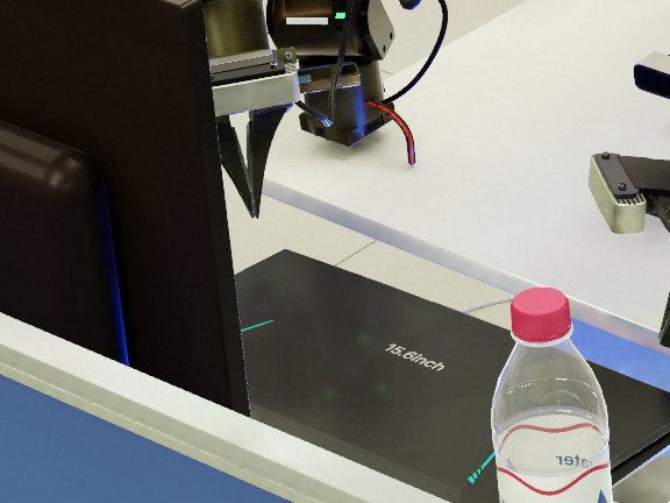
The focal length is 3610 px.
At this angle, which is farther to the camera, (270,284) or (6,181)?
(270,284)

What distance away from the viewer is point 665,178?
7.311 ft

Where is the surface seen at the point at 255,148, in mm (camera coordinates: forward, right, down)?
(2456, -54, -70)

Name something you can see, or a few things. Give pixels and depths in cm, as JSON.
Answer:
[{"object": "clear water bottle", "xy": [560, 437], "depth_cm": 198.3}]

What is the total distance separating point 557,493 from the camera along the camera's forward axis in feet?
6.564

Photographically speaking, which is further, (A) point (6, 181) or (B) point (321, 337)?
(B) point (321, 337)

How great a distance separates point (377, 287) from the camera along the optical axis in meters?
2.415

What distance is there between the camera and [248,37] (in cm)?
244.5

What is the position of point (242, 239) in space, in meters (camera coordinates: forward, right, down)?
(4.172, -0.107, -0.014)

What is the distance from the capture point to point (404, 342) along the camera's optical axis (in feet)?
7.678

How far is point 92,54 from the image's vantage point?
5.900ft

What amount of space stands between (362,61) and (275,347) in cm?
44.4

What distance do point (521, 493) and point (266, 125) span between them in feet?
1.697

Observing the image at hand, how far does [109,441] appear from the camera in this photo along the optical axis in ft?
5.373

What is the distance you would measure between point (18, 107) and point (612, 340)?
37.30 inches

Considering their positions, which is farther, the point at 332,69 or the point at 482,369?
the point at 332,69

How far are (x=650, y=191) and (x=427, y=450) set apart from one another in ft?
0.687

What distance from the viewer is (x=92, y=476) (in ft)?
5.448
